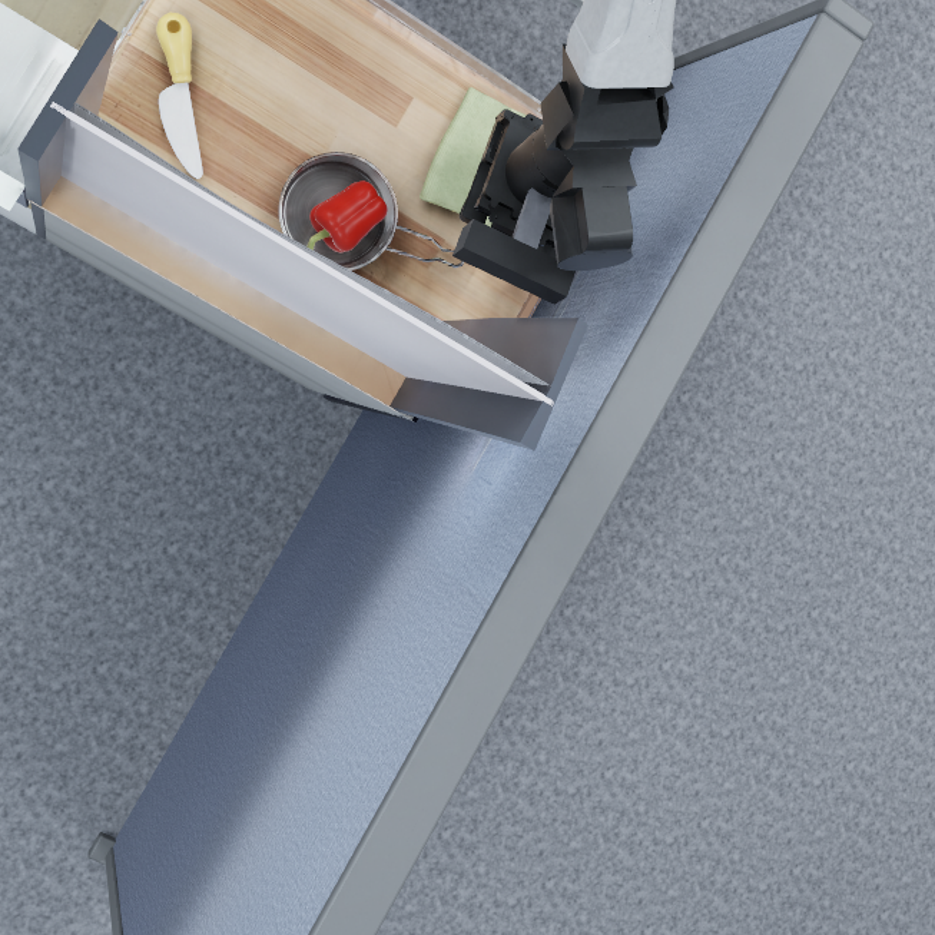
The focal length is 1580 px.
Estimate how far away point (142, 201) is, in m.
1.11
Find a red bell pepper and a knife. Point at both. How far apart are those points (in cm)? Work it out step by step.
Red bell pepper: pixel (352, 222), depth ≈ 130.0 cm
Knife: pixel (178, 125), depth ≈ 128.8 cm
Gap in the image plane ≈ 16.0 cm
Depth gap = 130.0 − 128.8 = 1.2 cm
Distance = √(gap in the image plane² + depth gap²) = √(16.0² + 1.2²) = 16.0 cm
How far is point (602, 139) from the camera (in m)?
1.11
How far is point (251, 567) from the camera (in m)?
1.92
